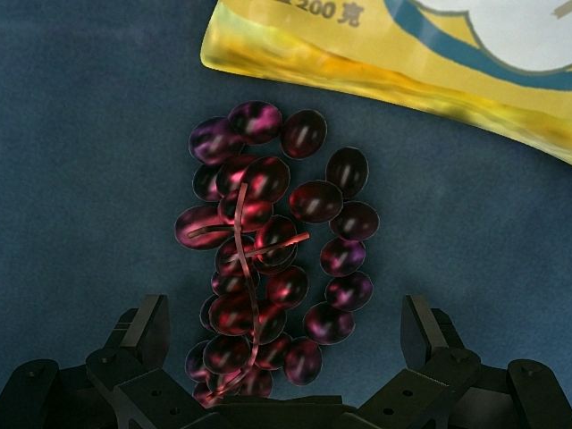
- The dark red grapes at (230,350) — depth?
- 23.3 cm
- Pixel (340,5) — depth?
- 17.6 cm
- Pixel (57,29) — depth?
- 21.1 cm
